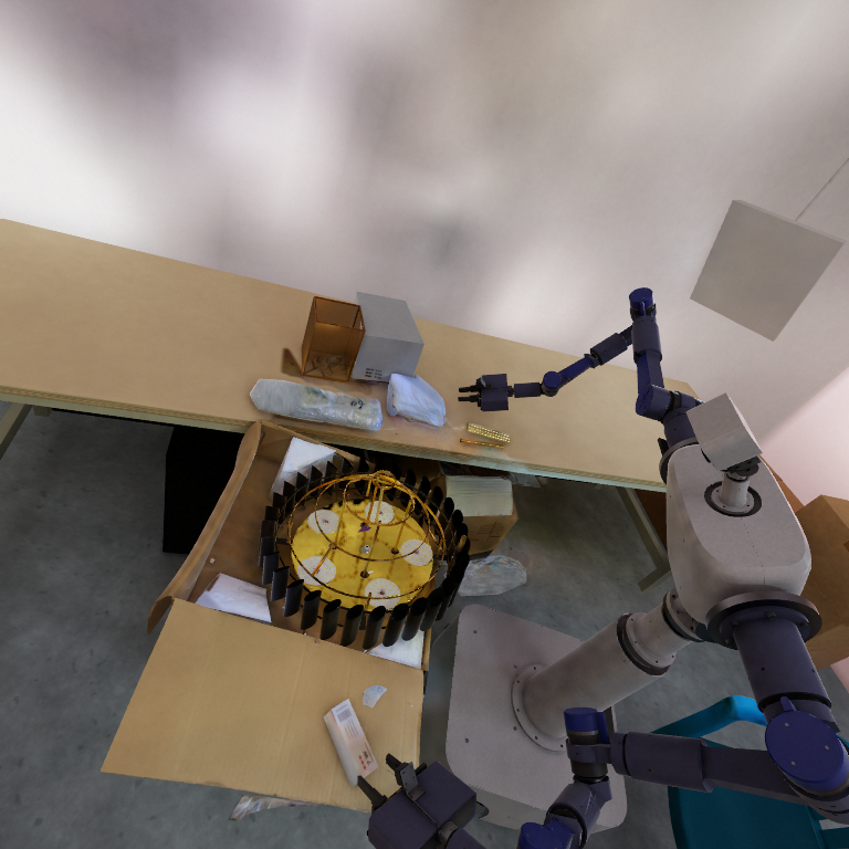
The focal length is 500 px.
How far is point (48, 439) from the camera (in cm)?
196.7
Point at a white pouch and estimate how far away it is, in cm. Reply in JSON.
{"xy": [418, 392], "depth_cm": 157.8}
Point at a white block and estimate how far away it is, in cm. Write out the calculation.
Position in the image: (236, 595)
Edge pixels: (205, 587), (268, 606)
Size in the image = sqrt((268 - 205)^2 + (606 - 587)^2) = 66 px
Real size: about 13.3 cm
Depth = focal length * real size / size in the image = 500 * 13.3 / 66 = 100.8 cm
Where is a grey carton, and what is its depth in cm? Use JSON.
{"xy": [392, 339], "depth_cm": 150.2}
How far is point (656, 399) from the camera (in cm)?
124.1
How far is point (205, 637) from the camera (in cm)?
90.2
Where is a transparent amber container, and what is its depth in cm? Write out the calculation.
Position in the image: (323, 355)
Edge pixels: (324, 377), (342, 301)
Size in the image = sqrt((342 - 324)^2 + (377 - 301)^2) = 78 px
Real size: about 23.9 cm
Depth = focal length * real size / size in the image = 500 * 23.9 / 78 = 153.2 cm
